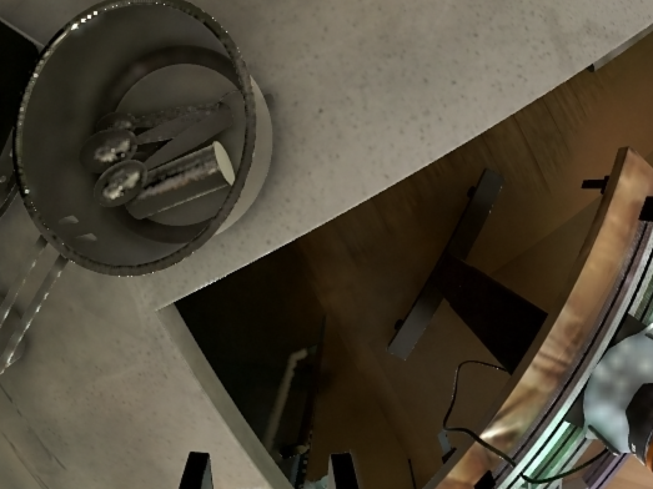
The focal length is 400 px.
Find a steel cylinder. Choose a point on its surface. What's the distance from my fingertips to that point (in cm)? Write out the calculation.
Where the fingertips would meet: at (270, 469), depth ~ 12.1 cm
Steel cylinder: at (211, 166), depth ~ 27.4 cm
Forward = object depth - fingertip depth = 27.4 - 12.1 = 15.3 cm
Right of the fingertips ~ -4.2 cm
Down from the fingertips ~ -11.9 cm
Total distance = sqrt(forward**2 + right**2 + down**2) = sqrt(15.3**2 + (-4.2)**2 + (-11.9)**2) = 19.8 cm
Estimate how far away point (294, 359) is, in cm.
62.9
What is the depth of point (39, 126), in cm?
25.1
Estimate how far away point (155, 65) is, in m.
0.32
